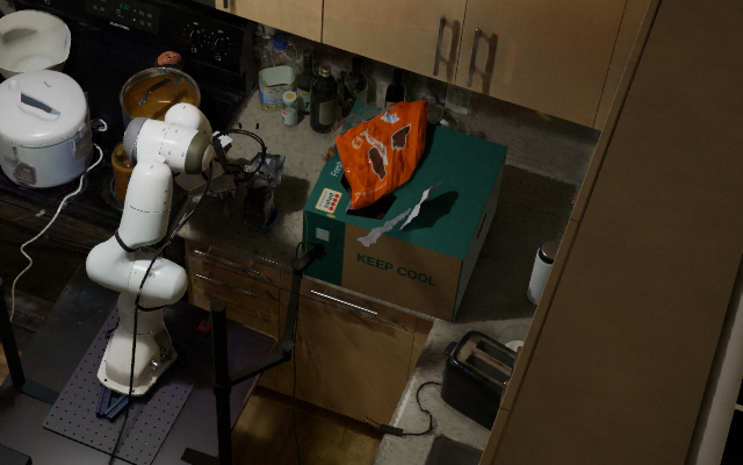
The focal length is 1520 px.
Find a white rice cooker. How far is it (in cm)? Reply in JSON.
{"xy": [55, 158], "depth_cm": 415.7}
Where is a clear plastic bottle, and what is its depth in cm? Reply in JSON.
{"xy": [280, 62], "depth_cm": 438.9}
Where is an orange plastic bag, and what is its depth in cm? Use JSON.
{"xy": [372, 170], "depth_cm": 401.7}
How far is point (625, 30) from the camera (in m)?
3.529
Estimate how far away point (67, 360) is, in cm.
401.3
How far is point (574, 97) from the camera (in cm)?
375.4
